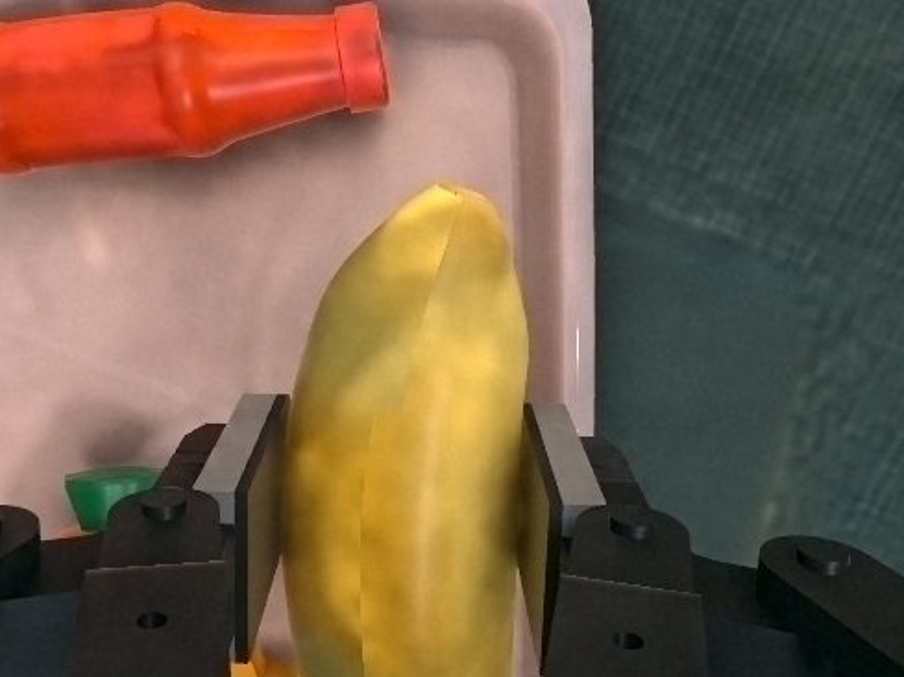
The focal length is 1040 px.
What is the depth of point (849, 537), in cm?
23.1
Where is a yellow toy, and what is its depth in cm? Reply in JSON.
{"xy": [450, 339], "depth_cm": 13.4}
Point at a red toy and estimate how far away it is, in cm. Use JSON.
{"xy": [267, 76], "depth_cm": 18.5}
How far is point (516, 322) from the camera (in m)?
0.14
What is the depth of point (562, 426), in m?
0.14
